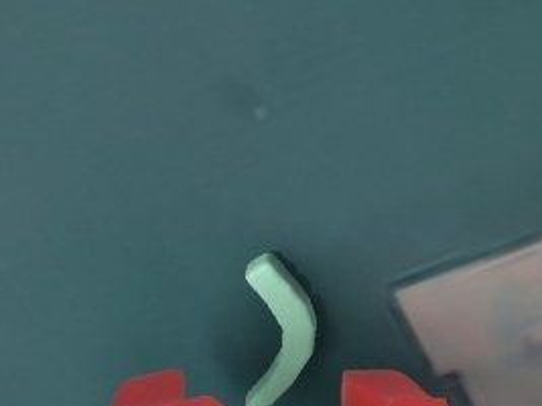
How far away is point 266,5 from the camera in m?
0.188

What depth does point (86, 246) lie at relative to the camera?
0.209 m

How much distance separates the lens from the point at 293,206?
20.3cm

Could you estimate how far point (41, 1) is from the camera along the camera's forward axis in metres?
0.189

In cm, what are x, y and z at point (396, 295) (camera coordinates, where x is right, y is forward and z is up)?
(2.1, 21.0, -1.6)

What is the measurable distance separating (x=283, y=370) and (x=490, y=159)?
50 mm

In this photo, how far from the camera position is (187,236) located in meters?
0.207

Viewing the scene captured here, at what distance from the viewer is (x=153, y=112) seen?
0.197 meters

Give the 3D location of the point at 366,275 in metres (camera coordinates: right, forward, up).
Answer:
(0.016, 0.208, -0.012)

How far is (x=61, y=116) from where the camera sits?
198 mm

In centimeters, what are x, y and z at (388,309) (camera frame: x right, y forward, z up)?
(2.0, 21.1, -1.8)

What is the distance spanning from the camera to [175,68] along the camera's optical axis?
0.634 ft

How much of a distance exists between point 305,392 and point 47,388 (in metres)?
0.047

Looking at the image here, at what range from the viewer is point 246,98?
19.5 cm
